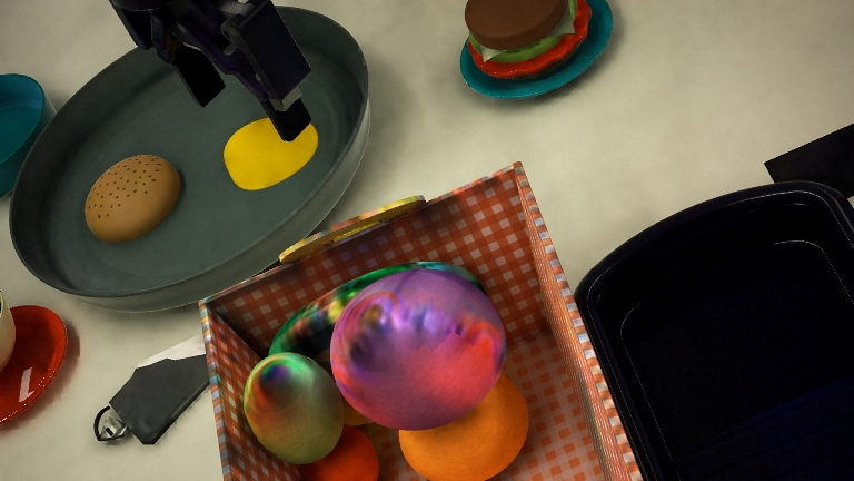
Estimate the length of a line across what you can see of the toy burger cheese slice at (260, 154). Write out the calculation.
True size ≈ 6.1 cm
Endpoints: (228, 171), (314, 127)
Size in pixels = √((314 - 228)² + (171 - 127)²) = 97 px
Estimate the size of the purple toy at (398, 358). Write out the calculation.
True size ≈ 8.2 cm
Endpoints: (339, 389), (496, 310)
Size in pixels = √((496 - 339)² + (389 - 310)²) = 176 px
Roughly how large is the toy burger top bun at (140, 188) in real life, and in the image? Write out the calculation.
True size ≈ 6.5 cm
Endpoints: (94, 235), (167, 162)
Size in pixels = √((167 - 94)² + (235 - 162)²) = 103 px
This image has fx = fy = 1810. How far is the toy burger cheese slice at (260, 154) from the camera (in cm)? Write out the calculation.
Distance from the camera = focal length · true size / size in pixels = 1810 · 6.1 / 97 = 113.8 cm
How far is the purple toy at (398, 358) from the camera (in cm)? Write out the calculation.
Distance from the camera = focal length · true size / size in pixels = 1810 · 8.2 / 176 = 84.3 cm
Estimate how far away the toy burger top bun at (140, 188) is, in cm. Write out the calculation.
Distance from the camera = focal length · true size / size in pixels = 1810 · 6.5 / 103 = 114.2 cm
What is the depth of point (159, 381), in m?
1.043
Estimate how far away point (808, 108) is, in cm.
100.0
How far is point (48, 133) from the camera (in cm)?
120.2
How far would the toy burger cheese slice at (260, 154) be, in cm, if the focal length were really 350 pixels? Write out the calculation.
Distance from the camera = focal length · true size / size in pixels = 350 · 6.1 / 97 = 22.0 cm
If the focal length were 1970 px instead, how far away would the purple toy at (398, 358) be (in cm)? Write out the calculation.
Distance from the camera = focal length · true size / size in pixels = 1970 · 8.2 / 176 = 91.8 cm
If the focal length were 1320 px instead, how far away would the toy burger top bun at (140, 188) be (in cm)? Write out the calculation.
Distance from the camera = focal length · true size / size in pixels = 1320 · 6.5 / 103 = 83.3 cm
